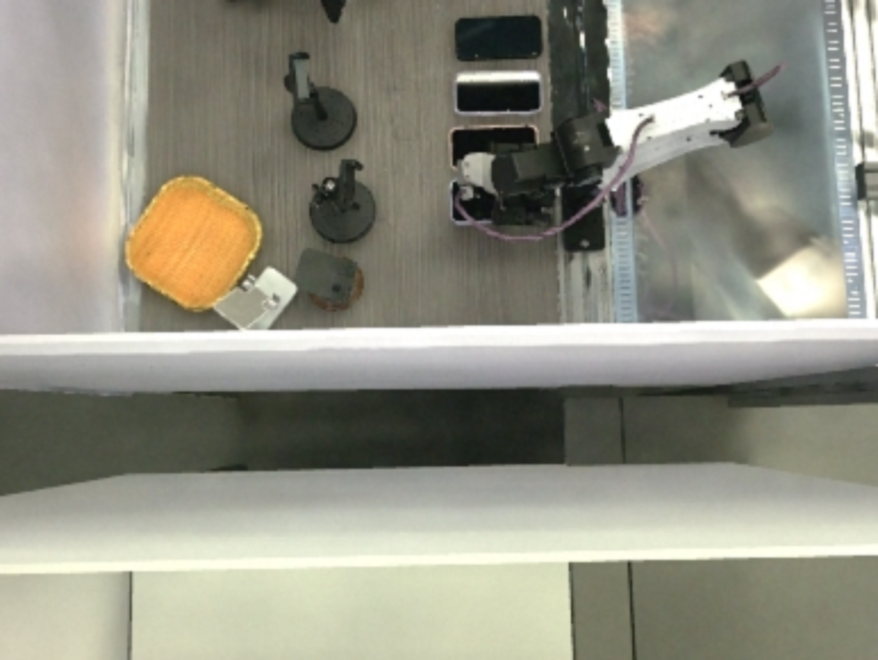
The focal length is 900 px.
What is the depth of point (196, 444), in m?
2.249
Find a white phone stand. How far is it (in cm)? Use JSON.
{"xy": [258, 297], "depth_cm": 145.6}
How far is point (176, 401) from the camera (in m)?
2.265
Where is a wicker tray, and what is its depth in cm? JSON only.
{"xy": [196, 246], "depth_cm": 153.6}
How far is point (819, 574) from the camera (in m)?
1.441
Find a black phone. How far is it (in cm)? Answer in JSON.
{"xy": [517, 35], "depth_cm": 156.3}
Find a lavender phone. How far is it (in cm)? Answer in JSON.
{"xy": [485, 99], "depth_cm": 154.9}
